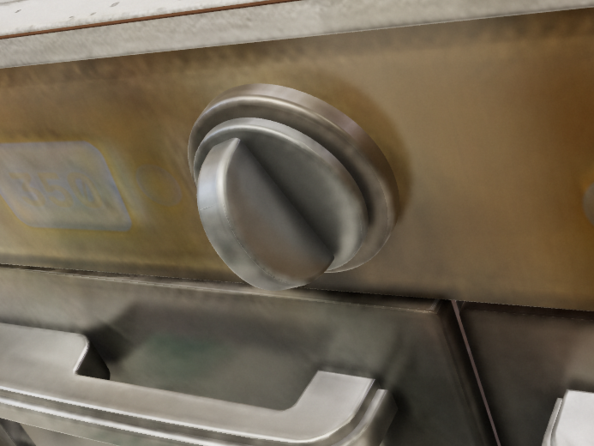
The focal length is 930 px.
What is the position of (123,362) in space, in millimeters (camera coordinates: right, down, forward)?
(-68, 55, 362)

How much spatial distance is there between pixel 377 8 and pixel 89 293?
0.182 metres

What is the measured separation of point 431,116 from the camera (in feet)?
0.716

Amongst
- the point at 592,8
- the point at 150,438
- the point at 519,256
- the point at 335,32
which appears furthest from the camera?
the point at 150,438

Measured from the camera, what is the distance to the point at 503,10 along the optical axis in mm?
189

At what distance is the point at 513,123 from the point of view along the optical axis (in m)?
0.210

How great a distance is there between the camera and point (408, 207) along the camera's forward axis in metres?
0.241

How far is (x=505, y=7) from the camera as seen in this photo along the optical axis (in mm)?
188

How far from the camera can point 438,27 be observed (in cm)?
20.2

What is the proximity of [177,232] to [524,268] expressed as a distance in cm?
11.0

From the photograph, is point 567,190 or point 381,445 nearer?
point 567,190

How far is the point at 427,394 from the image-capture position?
282mm

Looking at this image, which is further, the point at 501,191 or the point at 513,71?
the point at 501,191

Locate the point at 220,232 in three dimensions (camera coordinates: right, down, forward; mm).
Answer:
(-19, 2, 225)

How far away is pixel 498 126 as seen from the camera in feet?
0.695

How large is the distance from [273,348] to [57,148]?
95mm
